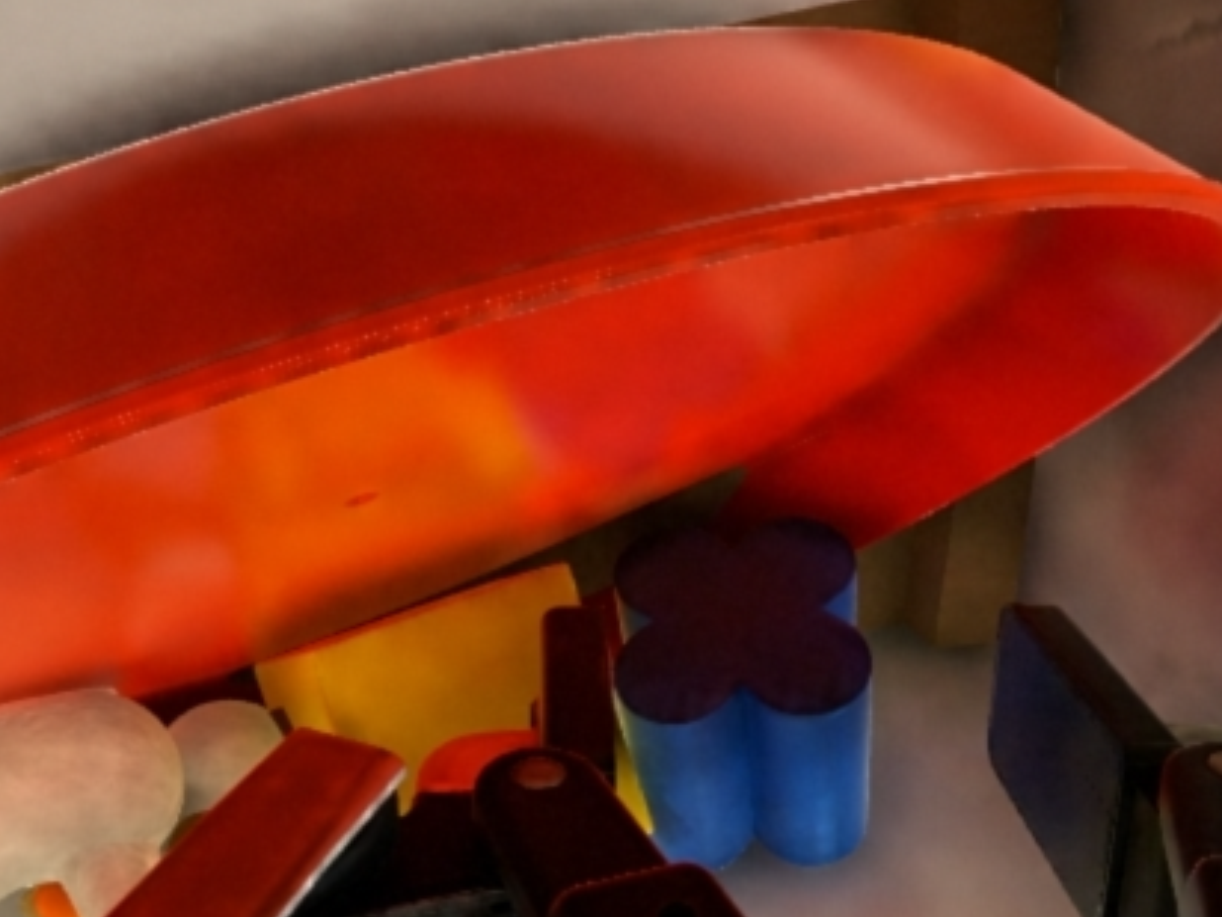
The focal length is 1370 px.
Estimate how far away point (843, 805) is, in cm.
20.2
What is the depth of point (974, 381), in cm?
18.4
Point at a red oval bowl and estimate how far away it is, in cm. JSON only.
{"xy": [446, 274], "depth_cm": 6.4}
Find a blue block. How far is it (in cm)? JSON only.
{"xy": [790, 740], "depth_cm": 19.0}
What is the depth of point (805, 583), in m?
0.201
